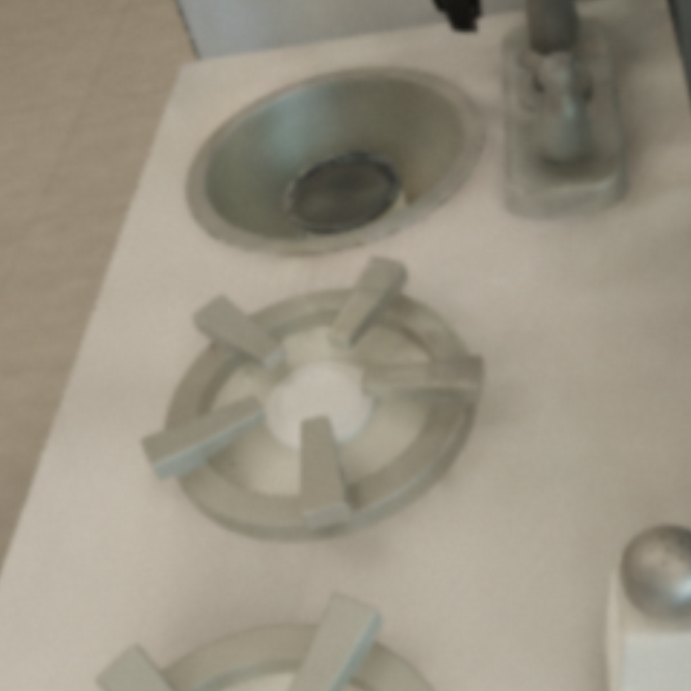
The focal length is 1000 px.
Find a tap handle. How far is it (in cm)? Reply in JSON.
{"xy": [559, 96], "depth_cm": 44.5}
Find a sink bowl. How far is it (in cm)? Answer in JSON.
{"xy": [255, 218], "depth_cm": 57.3}
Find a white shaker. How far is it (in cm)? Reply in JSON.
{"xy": [657, 689], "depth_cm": 28.2}
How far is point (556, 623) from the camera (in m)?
0.34
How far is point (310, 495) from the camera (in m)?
0.36
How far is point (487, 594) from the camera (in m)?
0.35
